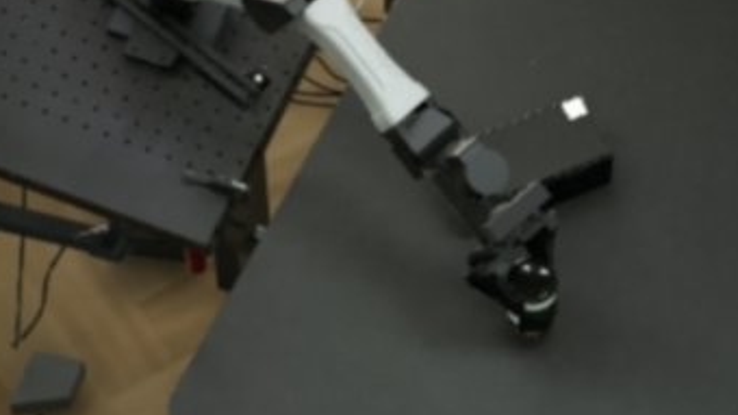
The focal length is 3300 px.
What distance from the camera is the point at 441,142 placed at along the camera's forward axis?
4.071 m

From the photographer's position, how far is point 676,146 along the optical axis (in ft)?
14.303

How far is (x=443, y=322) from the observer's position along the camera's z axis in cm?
423.8

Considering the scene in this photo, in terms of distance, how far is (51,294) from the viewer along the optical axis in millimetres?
5091

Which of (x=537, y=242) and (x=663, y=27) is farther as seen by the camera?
(x=663, y=27)

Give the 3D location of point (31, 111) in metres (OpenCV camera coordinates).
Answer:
(-0.446, -0.126, 4.385)

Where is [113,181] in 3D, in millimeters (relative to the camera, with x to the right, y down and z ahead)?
(-334, -34, 4333)

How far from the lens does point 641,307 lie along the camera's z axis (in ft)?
13.929

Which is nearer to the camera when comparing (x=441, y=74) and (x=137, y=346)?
(x=441, y=74)

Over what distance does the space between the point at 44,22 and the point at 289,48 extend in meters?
0.333

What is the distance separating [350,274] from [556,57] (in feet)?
1.402

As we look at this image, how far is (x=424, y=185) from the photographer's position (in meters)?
4.335

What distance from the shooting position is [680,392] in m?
4.187

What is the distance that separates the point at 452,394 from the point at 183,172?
473 millimetres

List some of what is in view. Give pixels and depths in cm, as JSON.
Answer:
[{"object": "black box", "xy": [576, 185], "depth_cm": 429.7}]

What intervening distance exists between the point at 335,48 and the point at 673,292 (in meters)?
0.567

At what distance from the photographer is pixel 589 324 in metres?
4.234
